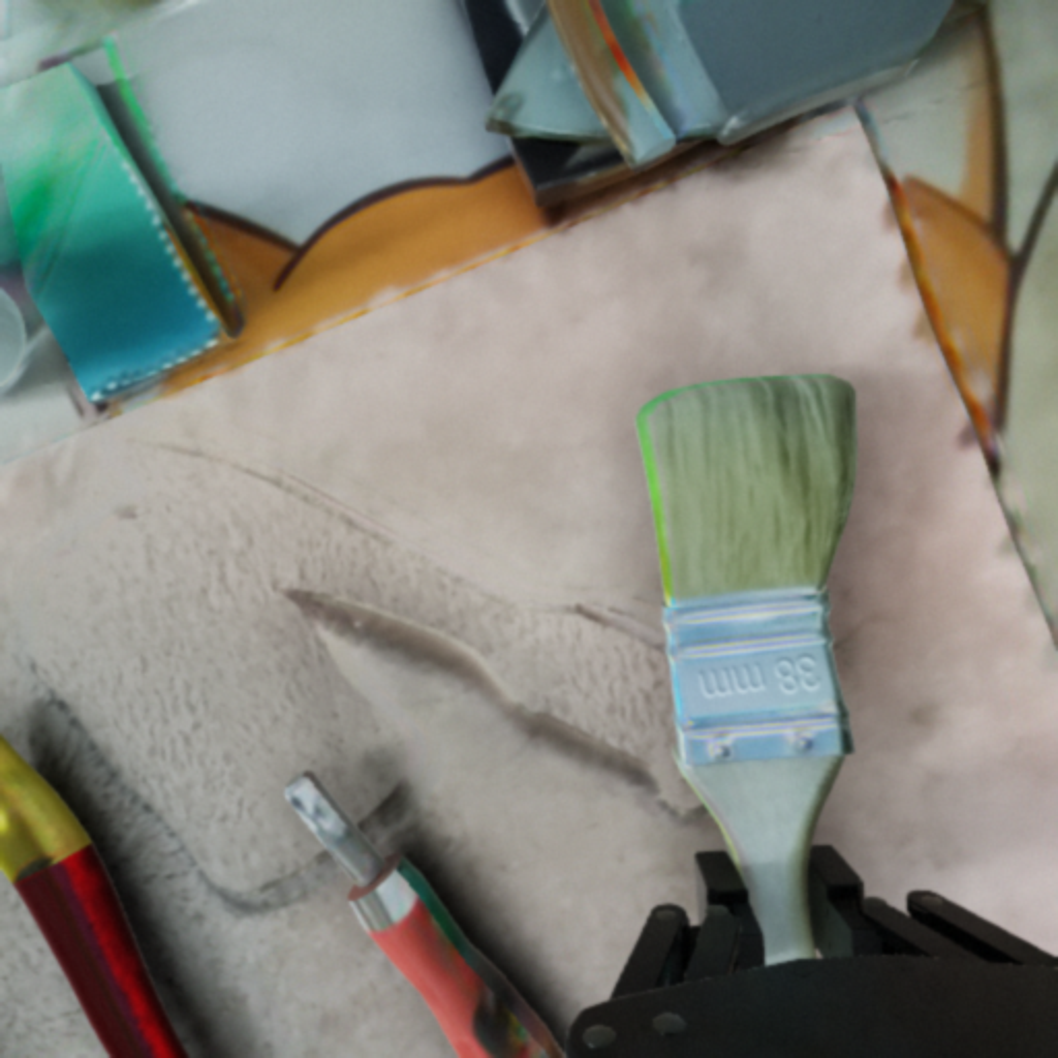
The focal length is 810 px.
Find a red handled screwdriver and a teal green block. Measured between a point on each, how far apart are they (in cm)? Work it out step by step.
Red handled screwdriver: pixel (499, 1017), depth ~ 18.8 cm
Teal green block: pixel (106, 310), depth ~ 19.9 cm
Offset in the image plane ~ 19.3 cm
Depth offset = 19.9 - 18.8 = 1.1 cm
Total distance = sqrt(offset in the image plane**2 + depth offset**2) = sqrt(19.3**2 + 1.1**2) = 19.3 cm
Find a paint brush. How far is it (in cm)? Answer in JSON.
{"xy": [738, 499], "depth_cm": 16.5}
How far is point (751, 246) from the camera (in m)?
0.197
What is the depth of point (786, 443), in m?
0.163
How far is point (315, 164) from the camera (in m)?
0.203
